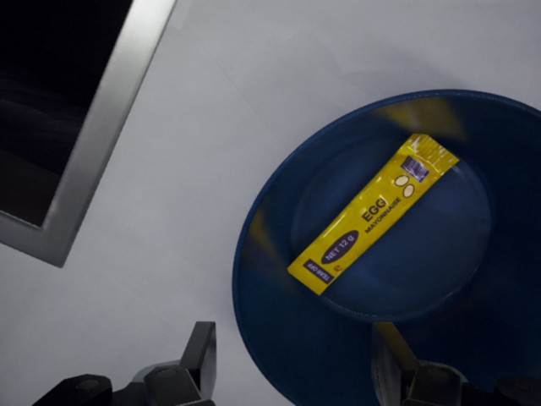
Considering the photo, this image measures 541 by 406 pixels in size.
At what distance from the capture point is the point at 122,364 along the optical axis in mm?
306

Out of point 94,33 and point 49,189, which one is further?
point 94,33

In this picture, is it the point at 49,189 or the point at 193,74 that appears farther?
the point at 49,189

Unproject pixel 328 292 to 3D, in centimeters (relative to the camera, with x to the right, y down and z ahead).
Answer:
(3.5, 5.4, 28.7)

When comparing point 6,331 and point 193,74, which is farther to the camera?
point 6,331

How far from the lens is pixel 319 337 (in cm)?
27.0

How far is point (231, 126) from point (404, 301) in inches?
5.85

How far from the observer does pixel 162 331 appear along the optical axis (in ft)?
0.979

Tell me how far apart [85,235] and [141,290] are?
0.047m

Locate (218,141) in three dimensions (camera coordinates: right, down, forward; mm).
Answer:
(-29, -34, 260)

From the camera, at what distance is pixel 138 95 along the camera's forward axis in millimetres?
252

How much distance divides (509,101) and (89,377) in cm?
17.9

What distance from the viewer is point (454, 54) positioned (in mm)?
248

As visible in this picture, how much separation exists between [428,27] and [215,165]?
13.3cm

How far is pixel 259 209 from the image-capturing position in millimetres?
206

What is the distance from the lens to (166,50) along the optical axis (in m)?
0.245

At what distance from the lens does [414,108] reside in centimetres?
20.4
